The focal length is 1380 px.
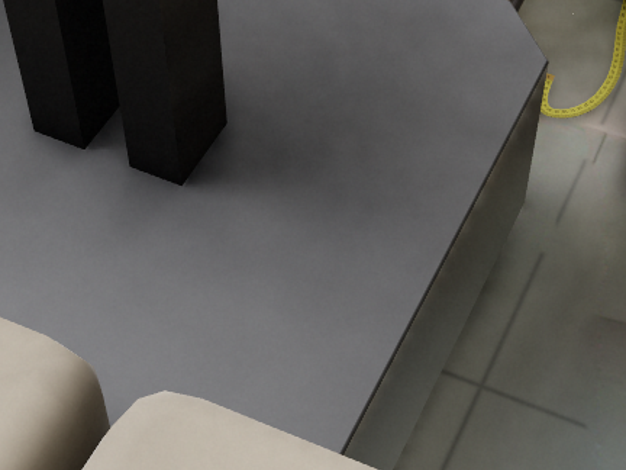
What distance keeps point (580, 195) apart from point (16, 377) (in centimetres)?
79.9

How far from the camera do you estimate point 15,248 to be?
1142 millimetres

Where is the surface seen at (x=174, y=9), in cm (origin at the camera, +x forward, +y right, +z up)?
(104.5, -10.3, 16.9)

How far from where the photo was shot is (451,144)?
1209 millimetres

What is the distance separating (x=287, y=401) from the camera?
3.448ft

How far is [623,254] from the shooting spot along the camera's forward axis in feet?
4.754

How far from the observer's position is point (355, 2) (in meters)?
1.322

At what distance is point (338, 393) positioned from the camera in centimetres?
105.4

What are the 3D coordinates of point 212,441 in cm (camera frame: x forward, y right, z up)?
(84.0, -5.9, -12.3)

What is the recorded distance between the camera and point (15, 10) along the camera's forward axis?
43.48 inches

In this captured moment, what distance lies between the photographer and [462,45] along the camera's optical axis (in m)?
1.285

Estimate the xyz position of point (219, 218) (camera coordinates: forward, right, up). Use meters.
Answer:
(1.160, -0.076, 0.014)

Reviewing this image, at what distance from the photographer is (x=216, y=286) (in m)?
1.117
